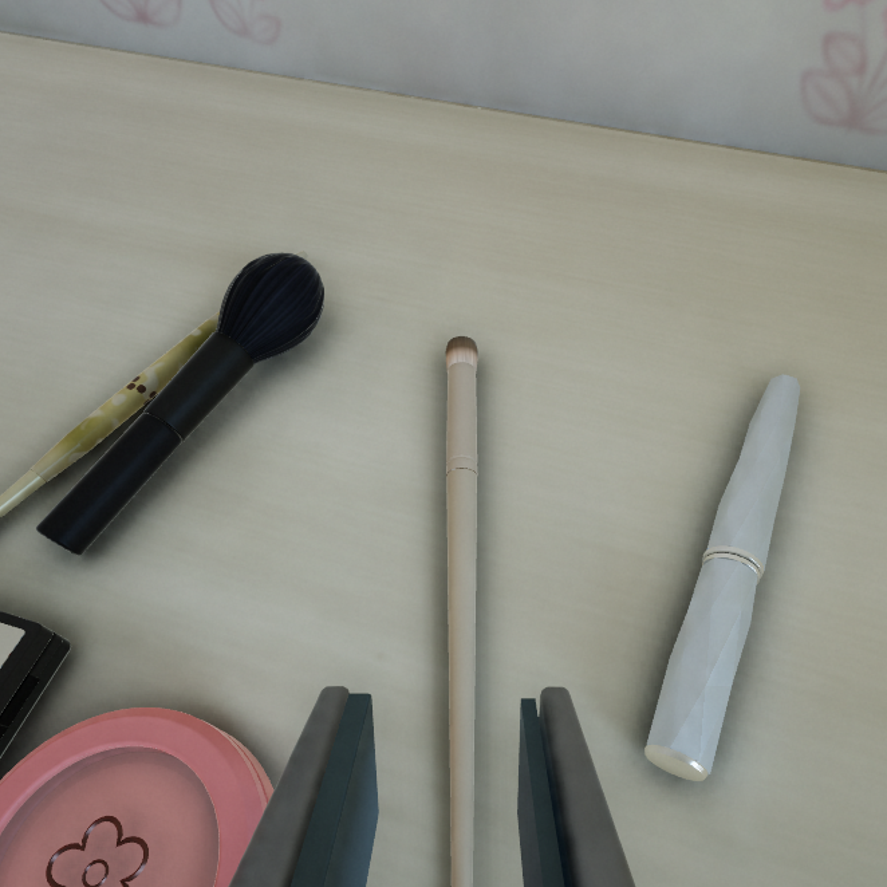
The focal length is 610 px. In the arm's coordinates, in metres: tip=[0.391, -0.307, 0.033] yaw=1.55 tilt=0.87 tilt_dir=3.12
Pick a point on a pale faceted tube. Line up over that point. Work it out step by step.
Pale faceted tube: pixel (730, 528)
Spot straight below the gripper: (455, 790)
Error right in the picture ≈ 0.067 m
Error up in the picture ≈ 0.056 m
Picture right, in the arm's axes = (cos(yaw), sin(yaw)) = (cos(1.55), sin(1.55)) = (0.021, 1.000)
Picture up, in the arm's axes = (-sin(yaw), cos(yaw)) = (-1.000, 0.021)
Move = error right × picture right + error up × picture up = 0.067 × (0.021, 1.000) + 0.056 × (-1.000, 0.021) = (-0.055, 0.068) m
Target = tip + move = (0.391, -0.307) + (-0.055, 0.068) = (0.336, -0.239) m
Length of the move = √((-0.055)² + 0.068²) = 0.087 m
Lined up to begin with (within 0.02 m)? 0.087 ≥ 0.02, so no
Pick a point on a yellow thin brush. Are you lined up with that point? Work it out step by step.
Yellow thin brush: pixel (117, 406)
Spot straight below the gripper: (455, 790)
Error right in the picture ≈ -0.101 m
Error up in the picture ≈ 0.102 m
Picture right, in the arm's axes = (cos(yaw), sin(yaw)) = (cos(1.55), sin(1.55)) = (0.021, 1.000)
Picture up, in the arm's axes = (-sin(yaw), cos(yaw)) = (-1.000, 0.021)
Move = error right × picture right + error up × picture up = -0.101 × (0.021, 1.000) + 0.102 × (-1.000, 0.021) = (-0.104, -0.099) m
Target = tip + move = (0.391, -0.307) + (-0.104, -0.099) = (0.287, -0.406) m
Length of the move = √((-0.104)² + (-0.099)²) = 0.144 m
Lined up (within 0.02 m)? 0.144 ≥ 0.02, so no
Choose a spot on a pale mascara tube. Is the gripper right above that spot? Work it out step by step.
Pale mascara tube: pixel (709, 667)
Spot straight below the gripper: (455, 790)
Error right in the picture ≈ 0.054 m
Error up in the picture ≈ 0.022 m
Picture right, in the arm's axes = (cos(yaw), sin(yaw)) = (cos(1.55), sin(1.55)) = (0.021, 1.000)
Picture up, in the arm's axes = (-sin(yaw), cos(yaw)) = (-1.000, 0.021)
Move = error right × picture right + error up × picture up = 0.054 × (0.021, 1.000) + 0.022 × (-1.000, 0.021) = (-0.021, 0.054) m
Target = tip + move = (0.391, -0.307) + (-0.021, 0.054) = (0.370, -0.253) m
Length of the move = √((-0.021)² + 0.054²) = 0.058 m
Lined up (within 0.02 m)? 0.058 ≥ 0.02, so no
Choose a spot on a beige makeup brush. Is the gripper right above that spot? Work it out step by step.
Beige makeup brush: pixel (462, 413)
Spot straight below the gripper: (455, 790)
Error right in the picture ≈ 0.001 m
Error up in the picture ≈ 0.097 m
Picture right, in the arm's axes = (cos(yaw), sin(yaw)) = (cos(1.55), sin(1.55)) = (0.021, 1.000)
Picture up, in the arm's axes = (-sin(yaw), cos(yaw)) = (-1.000, 0.021)
Move = error right × picture right + error up × picture up = 0.001 × (0.021, 1.000) + 0.097 × (-1.000, 0.021) = (-0.097, 0.003) m
Target = tip + move = (0.391, -0.307) + (-0.097, 0.003) = (0.294, -0.304) m
Length of the move = √((-0.097)² + 0.003²) = 0.097 m
Lined up (within 0.02 m)? 0.097 ≥ 0.02, so no
